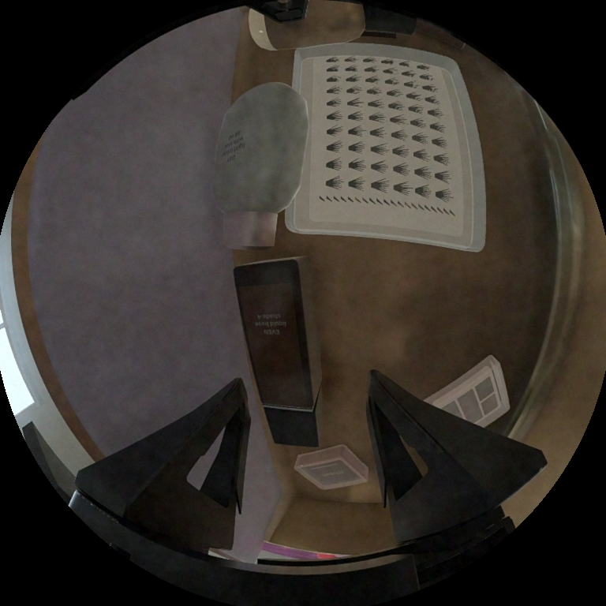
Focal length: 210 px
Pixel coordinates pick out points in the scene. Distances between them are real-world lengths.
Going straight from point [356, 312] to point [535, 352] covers 154 millimeters.
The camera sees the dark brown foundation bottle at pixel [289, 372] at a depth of 100 millimeters.
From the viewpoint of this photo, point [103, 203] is 44 millimeters away.
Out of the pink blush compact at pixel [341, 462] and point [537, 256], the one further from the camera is the pink blush compact at pixel [341, 462].
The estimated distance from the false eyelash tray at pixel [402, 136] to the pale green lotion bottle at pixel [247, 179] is 78 millimeters.
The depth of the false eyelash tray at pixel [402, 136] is 74 millimeters.
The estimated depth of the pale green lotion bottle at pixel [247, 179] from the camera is 73 millimeters.
